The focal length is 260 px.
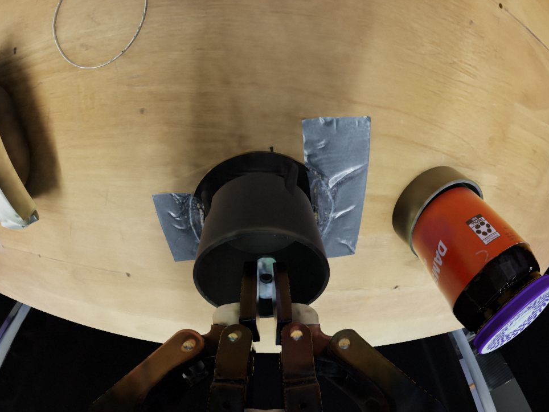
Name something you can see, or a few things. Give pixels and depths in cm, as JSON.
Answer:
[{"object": "jar", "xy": [451, 247], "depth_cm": 13.8}]

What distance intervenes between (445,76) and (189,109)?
0.183 metres

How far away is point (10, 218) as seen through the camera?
0.387 ft

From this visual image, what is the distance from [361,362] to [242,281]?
64 millimetres

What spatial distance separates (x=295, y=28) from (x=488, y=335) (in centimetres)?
20.9

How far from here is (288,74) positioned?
0.144 meters

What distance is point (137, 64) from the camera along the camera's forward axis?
132 millimetres

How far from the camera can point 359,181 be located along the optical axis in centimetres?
18.6

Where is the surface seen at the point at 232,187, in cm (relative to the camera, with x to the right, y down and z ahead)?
(-2.6, -1.1, 16.0)

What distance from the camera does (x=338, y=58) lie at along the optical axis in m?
0.139

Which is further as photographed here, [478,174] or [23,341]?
[23,341]

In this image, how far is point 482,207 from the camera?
0.453 feet

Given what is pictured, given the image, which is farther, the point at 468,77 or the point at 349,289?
the point at 349,289

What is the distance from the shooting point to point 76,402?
32.2 centimetres

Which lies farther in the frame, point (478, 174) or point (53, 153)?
point (478, 174)

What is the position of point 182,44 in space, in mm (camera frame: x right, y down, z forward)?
(-56, -99, 129)

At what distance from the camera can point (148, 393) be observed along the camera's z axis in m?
0.064

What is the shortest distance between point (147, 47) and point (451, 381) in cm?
91.7
